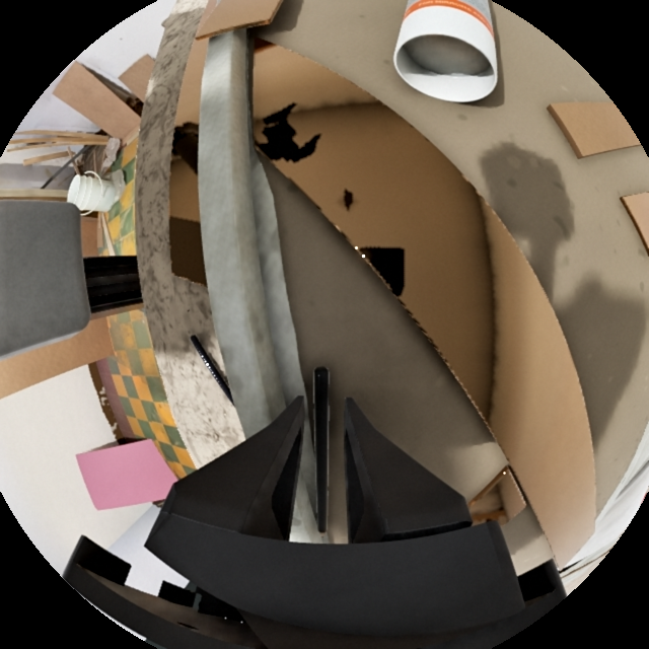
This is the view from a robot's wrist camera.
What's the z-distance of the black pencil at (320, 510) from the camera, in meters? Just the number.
0.139
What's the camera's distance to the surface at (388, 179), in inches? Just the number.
3.7
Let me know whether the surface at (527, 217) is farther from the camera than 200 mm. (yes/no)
no
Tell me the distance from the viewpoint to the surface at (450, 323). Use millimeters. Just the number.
102
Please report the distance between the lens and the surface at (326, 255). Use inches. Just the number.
4.5
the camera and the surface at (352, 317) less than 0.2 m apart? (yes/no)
yes
